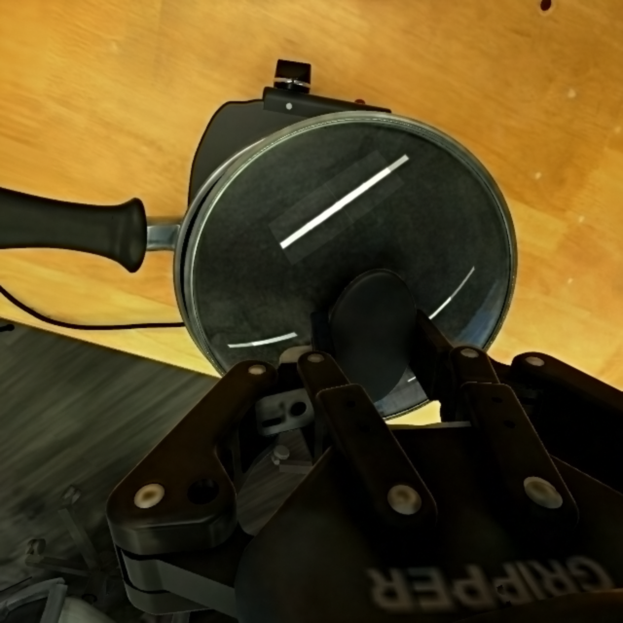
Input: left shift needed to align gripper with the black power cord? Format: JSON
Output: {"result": true}
